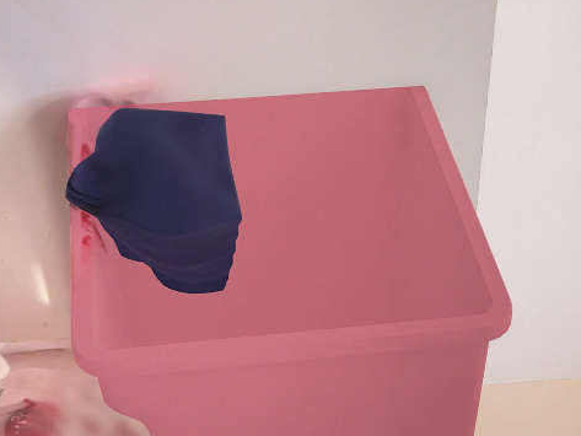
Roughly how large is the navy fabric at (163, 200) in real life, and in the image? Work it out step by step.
True size ≈ 14.1 cm
Opposite edges: (65, 191), (240, 207)
Size in the image = √((240 - 65)² + (207 - 191)²) = 176 px
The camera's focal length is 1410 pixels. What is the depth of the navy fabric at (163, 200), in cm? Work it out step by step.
Depth = focal length · true size / size in the image = 1410 · 14.1 / 176 = 113.0 cm
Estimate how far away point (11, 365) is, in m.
1.110
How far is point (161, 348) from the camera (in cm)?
102.0
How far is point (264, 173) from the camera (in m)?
1.314
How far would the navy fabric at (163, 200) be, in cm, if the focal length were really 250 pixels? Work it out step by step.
Depth = focal length · true size / size in the image = 250 · 14.1 / 176 = 20.0 cm
